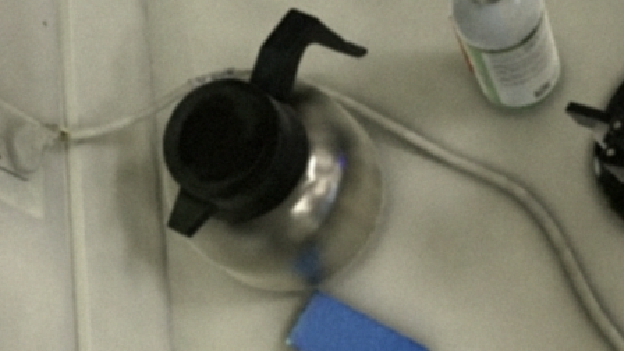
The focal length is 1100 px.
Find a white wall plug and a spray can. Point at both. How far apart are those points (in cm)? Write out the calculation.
White wall plug: pixel (25, 138), depth ≈ 77.3 cm
Spray can: pixel (482, 7), depth ≈ 75.3 cm
Difference in the image plane ≈ 32.8 cm
Depth difference = 77.3 - 75.3 = 2.0 cm
Distance = √(difference in the image plane² + depth difference²) = √(32.8² + 2.0²) = 32.9 cm
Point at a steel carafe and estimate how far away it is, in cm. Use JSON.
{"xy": [308, 185], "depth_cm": 81.5}
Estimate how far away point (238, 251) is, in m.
0.831
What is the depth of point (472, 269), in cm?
88.3
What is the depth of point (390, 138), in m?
0.937
